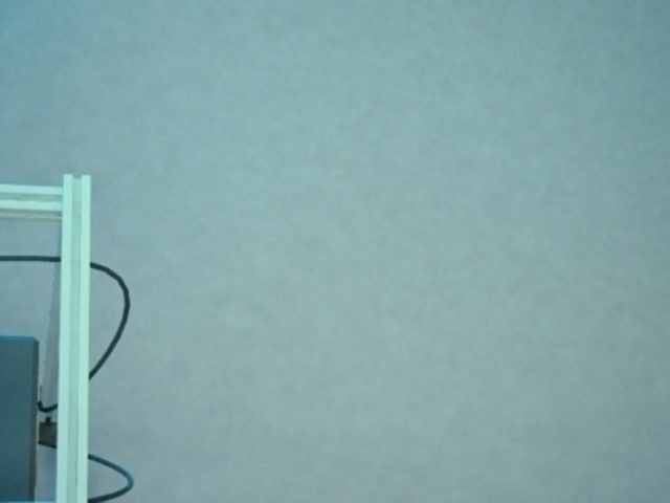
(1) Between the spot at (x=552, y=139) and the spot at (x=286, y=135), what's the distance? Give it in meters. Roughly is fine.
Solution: Approximately 0.4 m.
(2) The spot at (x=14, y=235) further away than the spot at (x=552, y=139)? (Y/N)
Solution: N
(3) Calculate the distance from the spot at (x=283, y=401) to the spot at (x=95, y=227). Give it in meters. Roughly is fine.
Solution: The distance is about 0.3 m.
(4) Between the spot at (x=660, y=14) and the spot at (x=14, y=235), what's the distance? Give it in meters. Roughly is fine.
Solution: Around 1.0 m.
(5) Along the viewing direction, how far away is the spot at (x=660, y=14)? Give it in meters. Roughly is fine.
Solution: Roughly 2.0 m.
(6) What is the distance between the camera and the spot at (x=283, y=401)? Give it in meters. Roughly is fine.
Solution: Somewhere near 1.6 m.
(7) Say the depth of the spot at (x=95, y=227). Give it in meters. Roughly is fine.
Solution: 1.6 m, roughly.
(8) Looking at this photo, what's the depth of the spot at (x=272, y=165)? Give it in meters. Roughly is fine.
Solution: I'd estimate 1.7 m.
